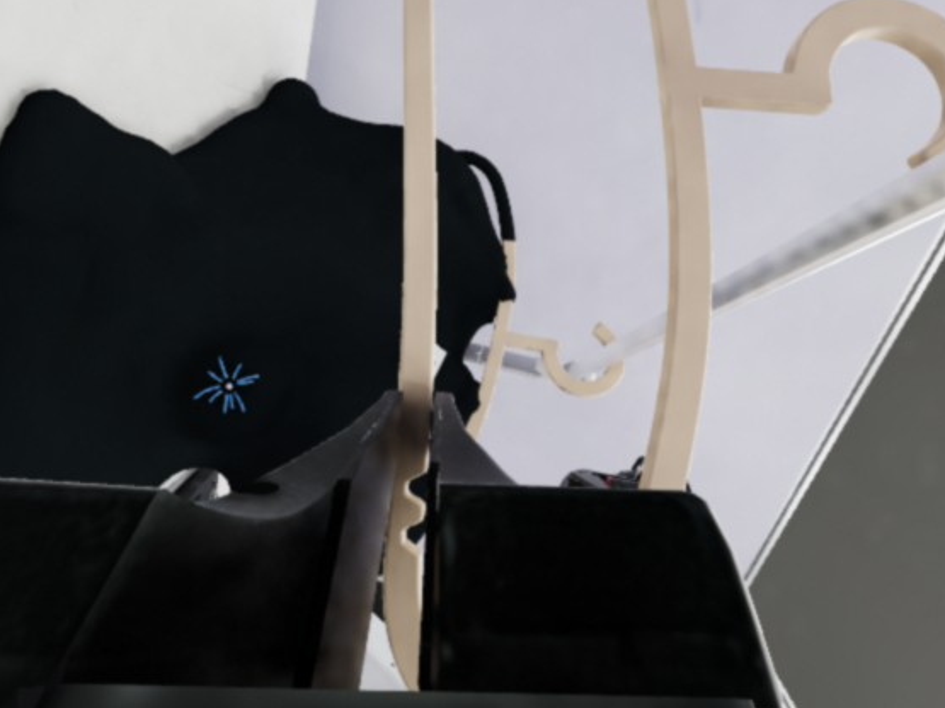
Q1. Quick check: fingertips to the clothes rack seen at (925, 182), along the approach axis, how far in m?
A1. 0.055 m

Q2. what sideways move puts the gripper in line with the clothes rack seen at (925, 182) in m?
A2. Right: 0.165 m

